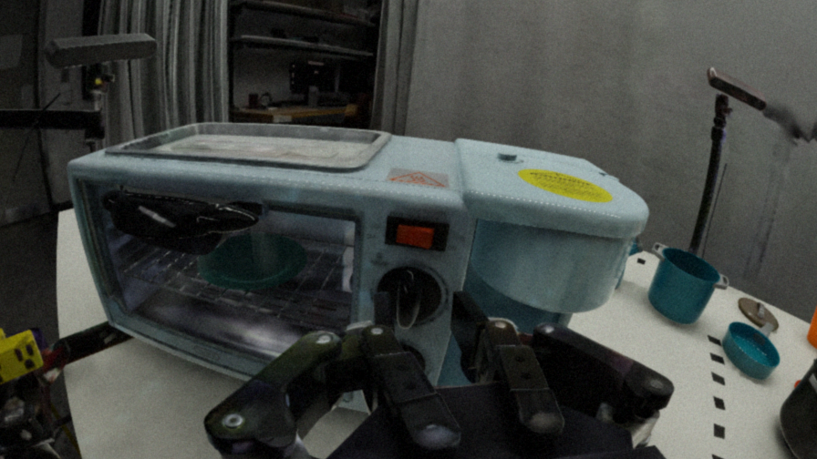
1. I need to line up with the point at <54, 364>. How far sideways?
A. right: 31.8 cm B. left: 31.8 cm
B
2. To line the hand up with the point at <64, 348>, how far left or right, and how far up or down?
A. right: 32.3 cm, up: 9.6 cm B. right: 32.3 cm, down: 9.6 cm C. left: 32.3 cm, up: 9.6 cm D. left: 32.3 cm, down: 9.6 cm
D
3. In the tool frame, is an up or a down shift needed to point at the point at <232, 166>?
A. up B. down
A
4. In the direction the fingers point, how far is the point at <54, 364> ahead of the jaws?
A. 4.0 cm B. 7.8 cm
A
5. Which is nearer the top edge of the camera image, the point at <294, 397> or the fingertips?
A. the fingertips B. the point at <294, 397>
A
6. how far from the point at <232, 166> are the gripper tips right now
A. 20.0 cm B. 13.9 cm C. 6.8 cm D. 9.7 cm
B
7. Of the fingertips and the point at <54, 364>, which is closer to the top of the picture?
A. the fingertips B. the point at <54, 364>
A
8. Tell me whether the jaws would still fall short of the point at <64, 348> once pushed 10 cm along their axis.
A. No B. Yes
A
